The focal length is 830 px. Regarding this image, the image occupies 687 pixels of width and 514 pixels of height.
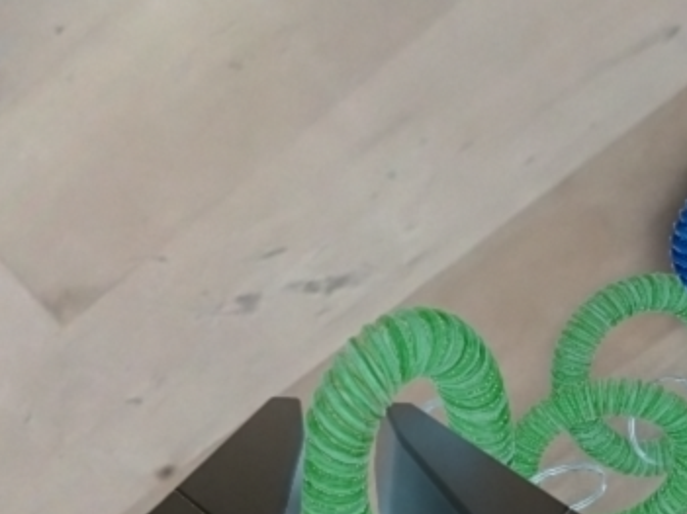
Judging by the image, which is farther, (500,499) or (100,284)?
(100,284)

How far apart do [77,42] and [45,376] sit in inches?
3.17

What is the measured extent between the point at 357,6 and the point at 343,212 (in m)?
0.05

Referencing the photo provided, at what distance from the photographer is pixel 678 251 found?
0.19 meters

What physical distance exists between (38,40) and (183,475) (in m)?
0.11

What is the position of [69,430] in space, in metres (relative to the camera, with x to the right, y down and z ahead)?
(-0.068, 0.044, 0.201)

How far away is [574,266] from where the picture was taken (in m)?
0.20

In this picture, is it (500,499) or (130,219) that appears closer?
(500,499)

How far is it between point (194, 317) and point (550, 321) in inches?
3.36

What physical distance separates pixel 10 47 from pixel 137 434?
0.10 m

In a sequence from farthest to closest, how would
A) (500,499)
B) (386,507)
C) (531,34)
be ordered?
(531,34) → (386,507) → (500,499)

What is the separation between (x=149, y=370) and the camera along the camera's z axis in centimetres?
19.9

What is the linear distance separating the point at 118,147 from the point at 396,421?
11.1 cm

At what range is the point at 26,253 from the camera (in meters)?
0.19

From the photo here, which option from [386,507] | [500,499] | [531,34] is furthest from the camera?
[531,34]

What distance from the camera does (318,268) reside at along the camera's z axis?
7.72 inches

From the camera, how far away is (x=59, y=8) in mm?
175

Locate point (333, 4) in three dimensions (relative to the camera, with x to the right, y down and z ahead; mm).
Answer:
(-2, -55, 181)

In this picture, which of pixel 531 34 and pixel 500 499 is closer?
pixel 500 499

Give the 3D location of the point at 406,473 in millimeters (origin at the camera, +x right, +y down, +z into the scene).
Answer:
(7, 24, 92)

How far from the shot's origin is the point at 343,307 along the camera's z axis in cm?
19.9

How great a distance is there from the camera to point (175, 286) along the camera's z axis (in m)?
0.19

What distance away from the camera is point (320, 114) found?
18.7 cm
